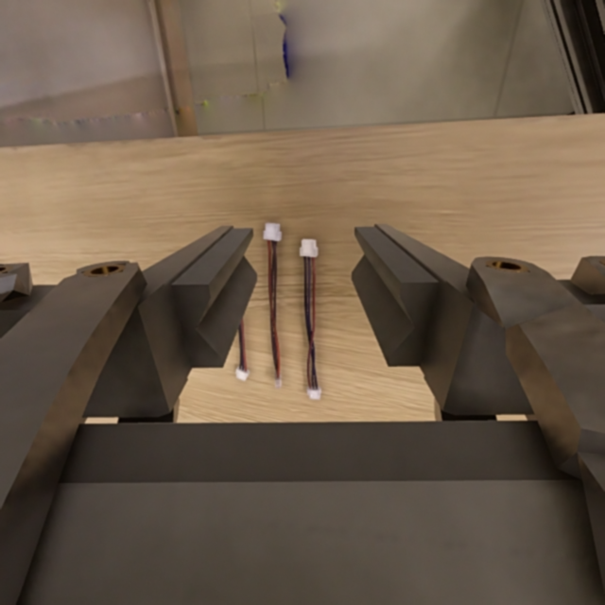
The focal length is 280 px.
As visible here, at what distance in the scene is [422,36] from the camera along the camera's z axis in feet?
2.139

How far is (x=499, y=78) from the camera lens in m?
0.649

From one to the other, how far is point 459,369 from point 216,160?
16.6 centimetres

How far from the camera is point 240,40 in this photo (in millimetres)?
746

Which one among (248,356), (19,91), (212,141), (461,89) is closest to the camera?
(212,141)

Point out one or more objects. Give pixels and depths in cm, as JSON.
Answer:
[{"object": "wire assembly", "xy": [276, 234], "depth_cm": 16.7}]

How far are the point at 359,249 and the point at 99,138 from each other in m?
0.709

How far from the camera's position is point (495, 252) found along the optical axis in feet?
0.476

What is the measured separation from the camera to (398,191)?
5.69 inches

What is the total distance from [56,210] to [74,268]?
4.7cm

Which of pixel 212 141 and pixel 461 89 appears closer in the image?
pixel 212 141

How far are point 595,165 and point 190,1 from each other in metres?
1.051

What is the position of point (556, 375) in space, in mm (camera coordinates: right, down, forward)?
(20, 6, 22)

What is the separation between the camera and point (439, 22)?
63.5 centimetres

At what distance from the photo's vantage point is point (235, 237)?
0.300ft

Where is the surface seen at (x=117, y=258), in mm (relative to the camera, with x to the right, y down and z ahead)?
(-142, -34, 214)

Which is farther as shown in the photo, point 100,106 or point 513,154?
point 100,106

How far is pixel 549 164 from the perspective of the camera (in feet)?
0.409
